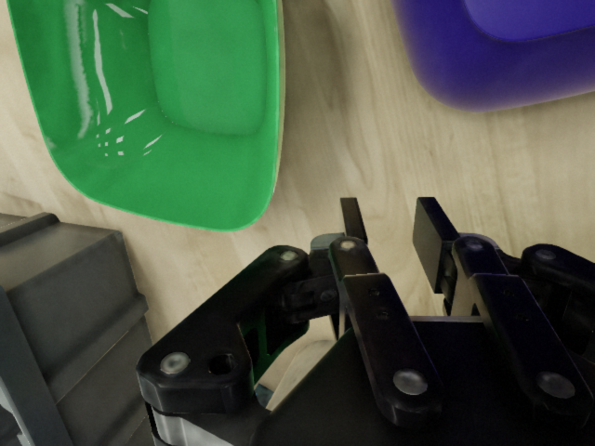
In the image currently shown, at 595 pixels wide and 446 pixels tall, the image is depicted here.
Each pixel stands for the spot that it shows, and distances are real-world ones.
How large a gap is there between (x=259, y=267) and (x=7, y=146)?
47.9cm

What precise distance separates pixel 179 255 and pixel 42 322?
0.133m

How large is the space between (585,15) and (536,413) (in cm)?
16.1

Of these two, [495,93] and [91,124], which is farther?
[91,124]

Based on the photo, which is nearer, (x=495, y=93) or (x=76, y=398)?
(x=495, y=93)

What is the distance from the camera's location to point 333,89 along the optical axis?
0.295 metres

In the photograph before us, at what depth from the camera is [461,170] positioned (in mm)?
285

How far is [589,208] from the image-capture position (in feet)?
0.866

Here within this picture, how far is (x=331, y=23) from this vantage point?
0.909 ft

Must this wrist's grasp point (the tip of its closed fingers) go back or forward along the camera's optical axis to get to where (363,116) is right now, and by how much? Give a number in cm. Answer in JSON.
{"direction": "forward", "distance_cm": 12.3}

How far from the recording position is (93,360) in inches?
16.09

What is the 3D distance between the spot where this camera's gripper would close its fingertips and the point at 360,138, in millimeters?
145

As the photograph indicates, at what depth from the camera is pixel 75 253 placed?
398 mm

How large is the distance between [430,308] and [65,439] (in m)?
0.349

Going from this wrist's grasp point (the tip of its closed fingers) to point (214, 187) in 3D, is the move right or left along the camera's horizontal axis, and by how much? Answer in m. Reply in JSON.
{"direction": "left", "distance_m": 0.100}

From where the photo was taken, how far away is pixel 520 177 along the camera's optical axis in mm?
272

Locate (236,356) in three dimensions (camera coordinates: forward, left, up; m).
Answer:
(0.086, 0.013, -0.028)

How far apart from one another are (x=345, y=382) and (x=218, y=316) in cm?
3.4

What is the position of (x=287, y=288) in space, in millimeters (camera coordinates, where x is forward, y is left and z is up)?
(120, 3, -19)

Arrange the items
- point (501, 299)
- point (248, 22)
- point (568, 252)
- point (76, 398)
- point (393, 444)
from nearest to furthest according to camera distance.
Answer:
1. point (393, 444)
2. point (501, 299)
3. point (568, 252)
4. point (248, 22)
5. point (76, 398)

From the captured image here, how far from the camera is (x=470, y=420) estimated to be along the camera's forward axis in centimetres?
7.3

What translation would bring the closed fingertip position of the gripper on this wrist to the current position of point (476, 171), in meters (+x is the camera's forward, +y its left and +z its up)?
(0.110, -0.086, 0.034)

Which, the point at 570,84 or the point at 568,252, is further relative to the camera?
the point at 570,84

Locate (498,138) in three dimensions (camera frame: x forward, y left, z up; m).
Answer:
(0.267, -0.131, 0.055)

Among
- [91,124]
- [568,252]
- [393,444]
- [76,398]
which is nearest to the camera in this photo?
[393,444]

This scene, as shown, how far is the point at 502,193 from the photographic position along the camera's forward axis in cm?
28.1

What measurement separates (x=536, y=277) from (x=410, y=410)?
72 millimetres
